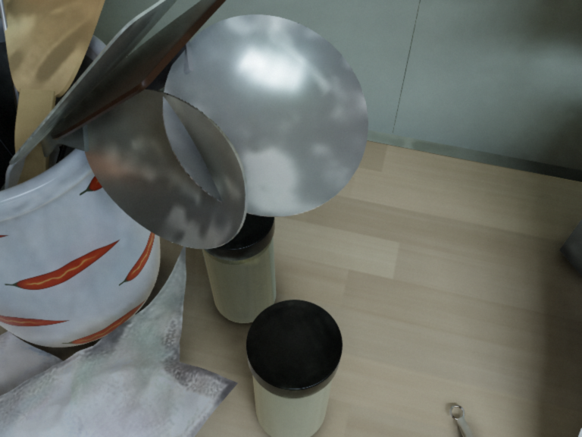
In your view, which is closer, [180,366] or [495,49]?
[180,366]

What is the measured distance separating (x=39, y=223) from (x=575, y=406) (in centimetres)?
35.4

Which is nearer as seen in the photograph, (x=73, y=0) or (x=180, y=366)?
(x=73, y=0)

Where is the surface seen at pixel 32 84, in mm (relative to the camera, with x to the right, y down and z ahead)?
(-141, -73, 326)

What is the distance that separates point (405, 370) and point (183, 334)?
15.8cm

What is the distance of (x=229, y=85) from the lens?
26.0 centimetres

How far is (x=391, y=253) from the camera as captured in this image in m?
0.465

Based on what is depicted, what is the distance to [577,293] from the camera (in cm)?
44.6

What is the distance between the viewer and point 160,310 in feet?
1.294

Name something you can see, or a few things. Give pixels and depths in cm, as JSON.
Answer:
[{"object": "dark turner", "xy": [154, 58], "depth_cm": 22.6}, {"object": "metal utensil", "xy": [464, 429], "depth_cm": 38.3}, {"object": "metal turner", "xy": [143, 23], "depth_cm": 25.5}]

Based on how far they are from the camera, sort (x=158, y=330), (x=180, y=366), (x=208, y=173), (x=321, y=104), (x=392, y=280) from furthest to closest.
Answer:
(x=392, y=280)
(x=158, y=330)
(x=180, y=366)
(x=321, y=104)
(x=208, y=173)

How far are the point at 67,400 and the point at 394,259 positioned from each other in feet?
0.824

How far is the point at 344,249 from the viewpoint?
0.467 metres

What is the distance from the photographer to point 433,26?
436 mm

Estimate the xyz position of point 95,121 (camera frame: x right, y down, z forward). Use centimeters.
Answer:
(-9.2, -4.6, 28.2)

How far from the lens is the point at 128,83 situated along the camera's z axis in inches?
8.99

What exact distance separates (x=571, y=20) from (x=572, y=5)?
0.011 meters

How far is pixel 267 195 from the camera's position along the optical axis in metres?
0.249
